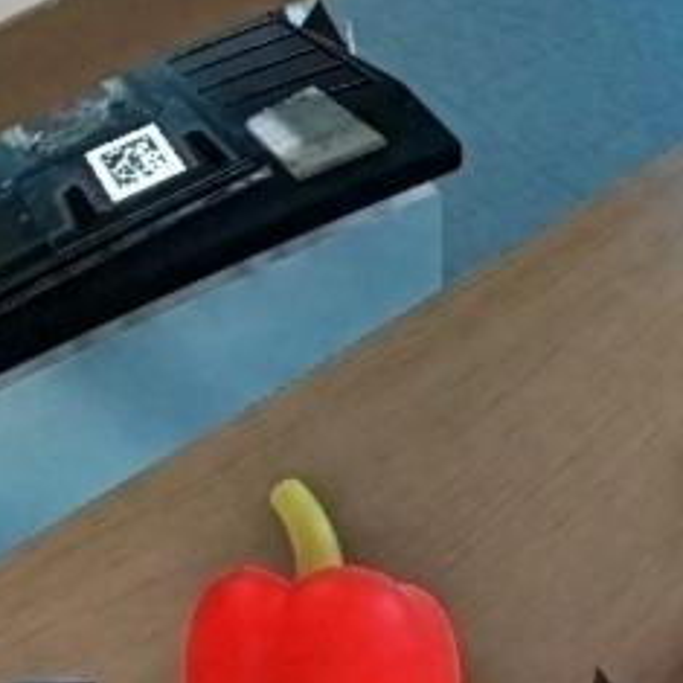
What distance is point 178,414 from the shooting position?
500 mm

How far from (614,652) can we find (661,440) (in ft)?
0.168

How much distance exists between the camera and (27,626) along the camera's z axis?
138 mm

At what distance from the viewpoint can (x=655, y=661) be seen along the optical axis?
118 millimetres

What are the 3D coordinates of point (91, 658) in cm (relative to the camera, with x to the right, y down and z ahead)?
(-5.5, 7.0, 13.3)

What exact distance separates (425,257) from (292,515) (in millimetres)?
392

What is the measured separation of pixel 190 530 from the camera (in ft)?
0.487

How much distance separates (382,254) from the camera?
47.0 cm

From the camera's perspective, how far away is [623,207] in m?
0.188

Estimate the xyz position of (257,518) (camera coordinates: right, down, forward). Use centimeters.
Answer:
(-1.9, 4.0, 14.8)

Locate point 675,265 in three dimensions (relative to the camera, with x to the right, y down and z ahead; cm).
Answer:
(9.3, -2.1, 17.4)

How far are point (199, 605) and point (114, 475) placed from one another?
1.497 ft

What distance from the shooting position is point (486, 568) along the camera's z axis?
5.34 inches

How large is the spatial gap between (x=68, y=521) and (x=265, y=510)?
5.0 cm

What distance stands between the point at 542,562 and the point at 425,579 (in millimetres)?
25

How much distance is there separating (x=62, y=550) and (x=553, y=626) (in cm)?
11.2

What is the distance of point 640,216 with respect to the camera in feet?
0.609

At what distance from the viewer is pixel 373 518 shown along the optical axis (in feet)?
0.477
